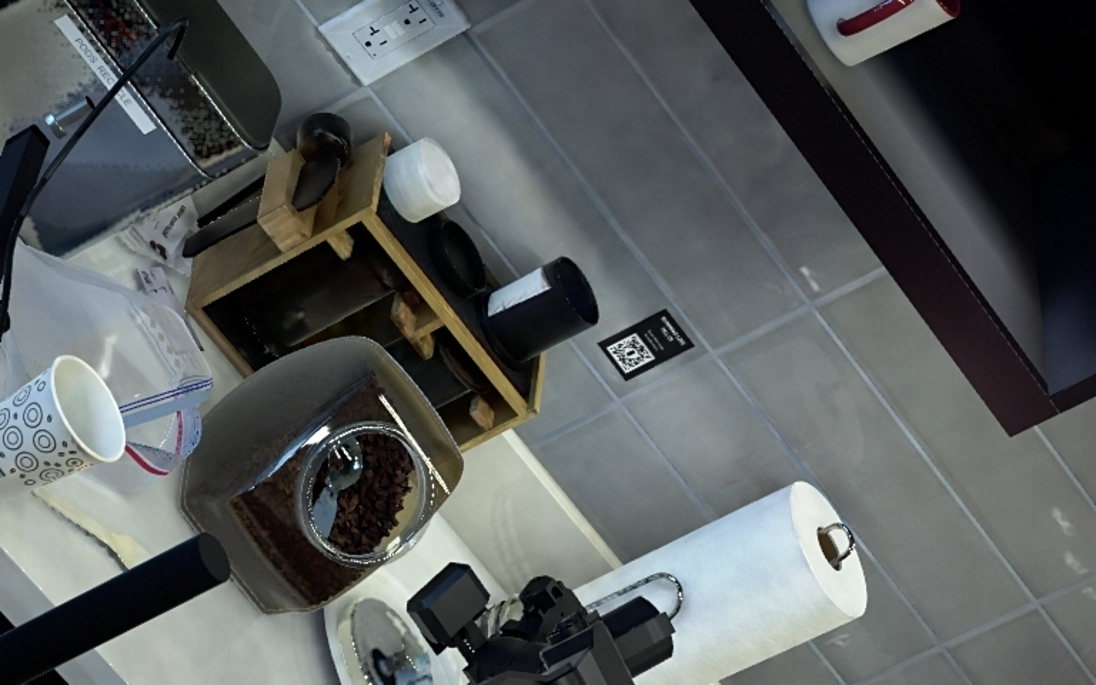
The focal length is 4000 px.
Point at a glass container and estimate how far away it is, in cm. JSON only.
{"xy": [273, 451], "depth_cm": 324.4}
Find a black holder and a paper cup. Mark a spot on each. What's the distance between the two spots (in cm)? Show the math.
Black holder: at (568, 310), depth ~ 348.0 cm
Paper cup: at (77, 423), depth ~ 303.9 cm
Offset across the image ~ 38.5 cm
Depth offset = 348.0 - 303.9 = 44.1 cm
Distance = sqrt(offset across the image**2 + depth offset**2) = sqrt(38.5**2 + 44.1**2) = 58.5 cm
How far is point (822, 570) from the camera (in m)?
3.583
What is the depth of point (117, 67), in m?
3.168
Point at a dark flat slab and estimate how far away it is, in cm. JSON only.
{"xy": [323, 180], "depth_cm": 341.0}
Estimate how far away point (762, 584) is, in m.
3.577
